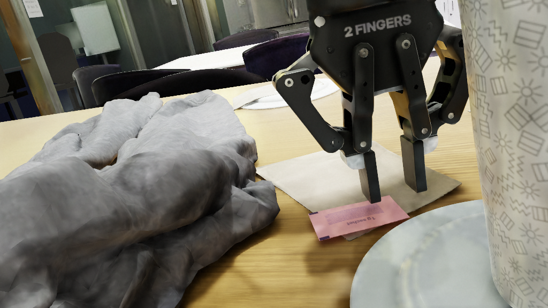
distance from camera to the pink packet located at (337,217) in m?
0.281 m
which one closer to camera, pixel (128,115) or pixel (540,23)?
Pixel (540,23)
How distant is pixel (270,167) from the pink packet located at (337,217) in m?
0.129 m
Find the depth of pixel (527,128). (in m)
0.130 m
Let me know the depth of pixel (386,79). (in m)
0.249 m
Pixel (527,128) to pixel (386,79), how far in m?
0.125 m
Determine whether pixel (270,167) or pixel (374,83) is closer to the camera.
Pixel (374,83)
